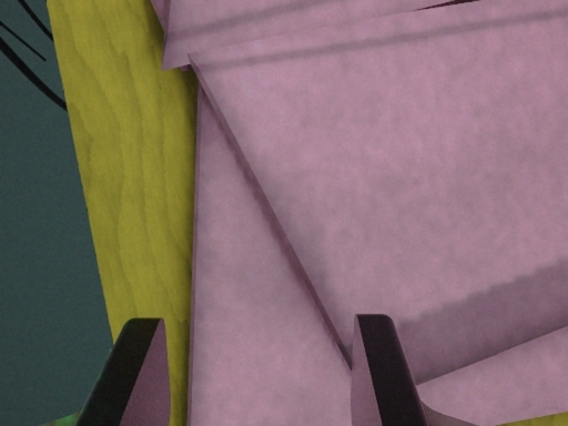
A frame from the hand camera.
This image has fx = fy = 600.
Give me the range from the camera to pixel x=334, y=184.

12.5 cm

In this picture, how far from the camera is pixel x=241, y=200?

12.9 cm

Camera-wise, pixel x=155, y=393 or pixel x=247, y=409, which is closer?

Pixel x=155, y=393

What depth would a depth sensor at the camera report for pixel x=487, y=411?

13.0 cm

Let me know the depth of pixel x=482, y=356.

12.5 cm

is pixel x=283, y=3 closer than 6 cm to the camera

No

